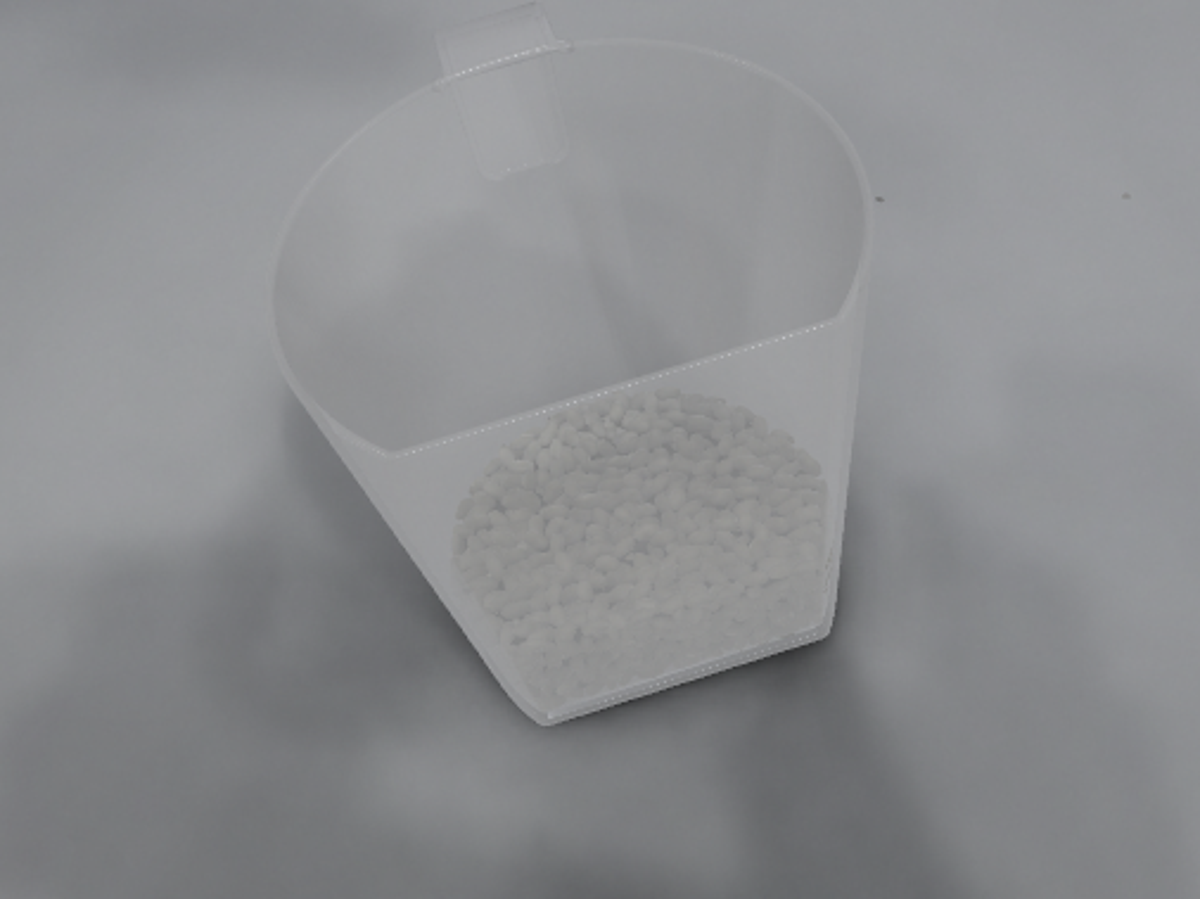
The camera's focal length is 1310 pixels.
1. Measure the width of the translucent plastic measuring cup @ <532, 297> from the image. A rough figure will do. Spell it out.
seven centimetres
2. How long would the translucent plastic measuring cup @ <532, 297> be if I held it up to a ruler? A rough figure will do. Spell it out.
ten centimetres
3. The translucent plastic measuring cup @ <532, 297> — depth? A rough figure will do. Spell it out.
twenty centimetres
